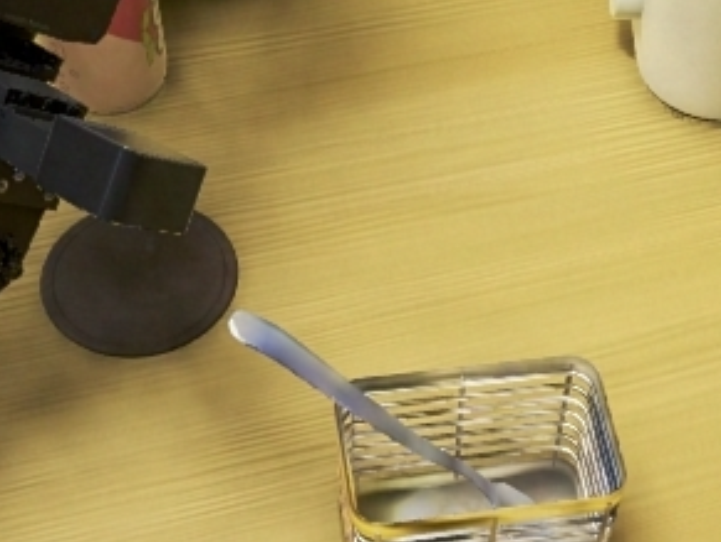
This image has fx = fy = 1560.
sensor-to-dark brown round coaster at x=184, y=283 distance: 817 millimetres
camera proximity pixel x=6, y=48 vs pixel x=652, y=243: Pixel x=6, y=48
the silver spoon at x=340, y=392 depth (from camera): 648 millimetres
